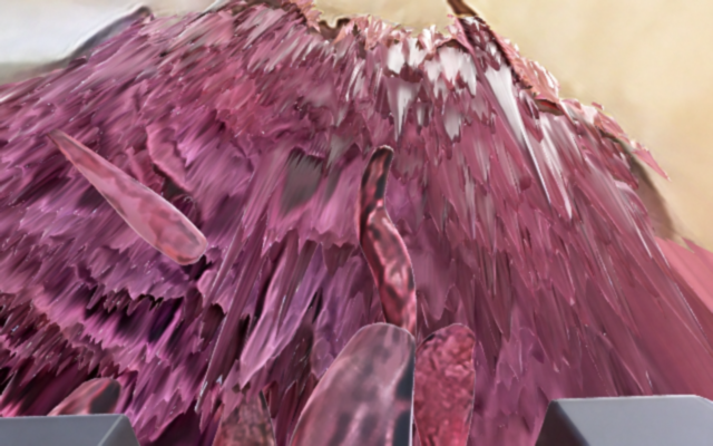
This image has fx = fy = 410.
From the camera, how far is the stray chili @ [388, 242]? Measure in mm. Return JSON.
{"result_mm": 235}

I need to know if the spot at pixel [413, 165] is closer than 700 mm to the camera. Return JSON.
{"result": true}

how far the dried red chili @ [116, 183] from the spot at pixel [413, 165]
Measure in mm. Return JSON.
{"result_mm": 183}

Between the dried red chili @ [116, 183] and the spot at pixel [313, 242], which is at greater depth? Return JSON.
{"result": "spot at pixel [313, 242]"}

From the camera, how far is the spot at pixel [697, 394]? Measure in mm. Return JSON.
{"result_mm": 197}

